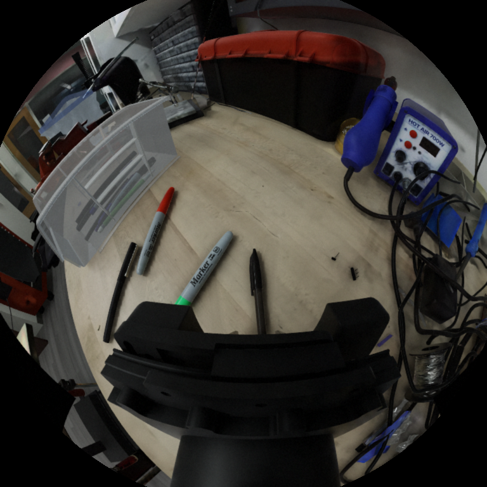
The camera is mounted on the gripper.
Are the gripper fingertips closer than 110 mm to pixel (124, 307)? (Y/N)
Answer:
N
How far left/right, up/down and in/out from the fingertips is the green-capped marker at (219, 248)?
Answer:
That's 41 mm left, 56 mm up and 64 mm forward.
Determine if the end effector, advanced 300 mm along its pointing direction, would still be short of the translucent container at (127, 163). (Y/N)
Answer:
N
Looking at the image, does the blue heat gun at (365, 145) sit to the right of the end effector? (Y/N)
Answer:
Y
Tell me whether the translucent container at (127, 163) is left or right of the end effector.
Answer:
Left, judging by the image.
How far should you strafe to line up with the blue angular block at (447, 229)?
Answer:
My estimate is 287 mm right.
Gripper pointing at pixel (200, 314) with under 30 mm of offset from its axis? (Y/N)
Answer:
N
